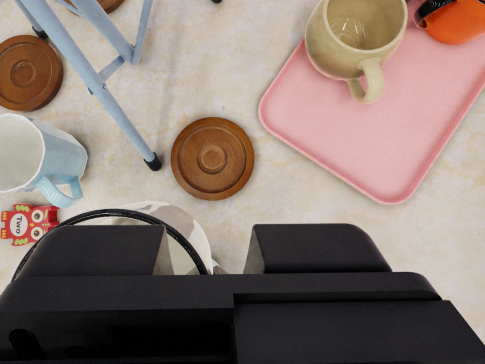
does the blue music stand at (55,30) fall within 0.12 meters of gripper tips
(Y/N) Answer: N
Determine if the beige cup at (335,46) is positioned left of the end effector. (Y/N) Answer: N
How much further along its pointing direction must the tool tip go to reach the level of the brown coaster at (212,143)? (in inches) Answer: 9.9
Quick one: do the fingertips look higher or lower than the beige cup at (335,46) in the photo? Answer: lower
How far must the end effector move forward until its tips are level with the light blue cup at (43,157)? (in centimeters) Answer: 16.8
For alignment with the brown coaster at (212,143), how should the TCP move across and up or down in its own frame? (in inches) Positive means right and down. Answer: [0.3, 2.0]
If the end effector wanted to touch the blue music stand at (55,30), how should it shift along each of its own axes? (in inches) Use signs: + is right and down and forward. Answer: [-4.1, -4.0, 5.0]
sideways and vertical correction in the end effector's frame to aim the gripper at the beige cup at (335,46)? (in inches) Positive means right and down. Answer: [5.5, -3.0]
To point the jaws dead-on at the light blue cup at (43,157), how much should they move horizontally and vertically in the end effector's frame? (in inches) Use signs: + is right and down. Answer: [-6.5, 0.8]
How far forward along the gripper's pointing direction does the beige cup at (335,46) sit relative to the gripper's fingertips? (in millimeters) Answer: 224
